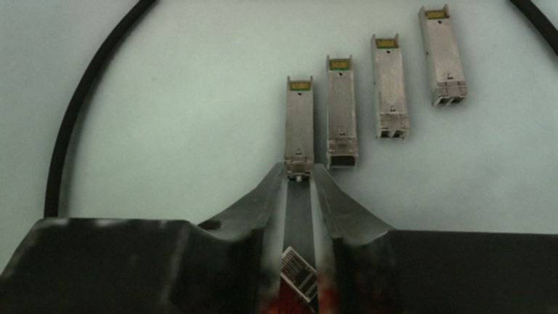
Query: If I'm looking through this camera, how far away is the long black cable at pixel (88, 80)?
Result: about 177 mm
Query: What is the distance between the silver transceiver module at pixel (301, 117) and the long black cable at pixel (88, 80), measured point to point?
Result: about 122 mm
Query: Report the depth value at the spot at pixel (431, 76).
Result: about 163 mm
Query: Depth to the silver transceiver module at pixel (301, 117), please.
Result: about 156 mm
Query: Looking from the camera, how much further away is the spot at pixel (68, 142) than the spot at pixel (547, 304)?
Result: about 141 mm
Query: Estimate depth: the spot at pixel (344, 124).
Result: about 157 mm
Query: I'd like the distance from the camera to the spot at pixel (164, 274).
Result: about 33 mm
